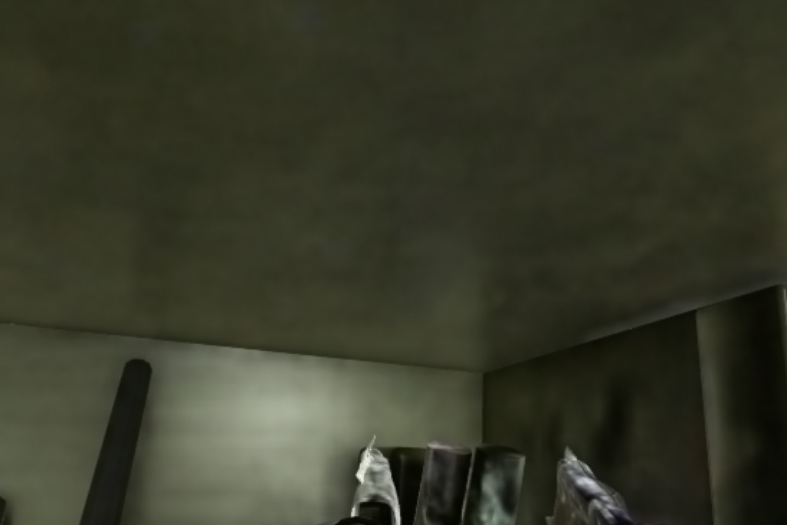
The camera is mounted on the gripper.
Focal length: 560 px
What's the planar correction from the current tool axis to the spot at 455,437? 0.6 inches right / 1.0 inches down
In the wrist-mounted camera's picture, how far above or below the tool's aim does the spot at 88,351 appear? 1.0 inches up
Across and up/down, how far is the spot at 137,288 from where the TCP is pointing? 4.1 inches left / 2.3 inches up
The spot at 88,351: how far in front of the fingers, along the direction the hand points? 3.5 inches
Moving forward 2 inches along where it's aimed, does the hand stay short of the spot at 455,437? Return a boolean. true
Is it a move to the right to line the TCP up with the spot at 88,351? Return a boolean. false
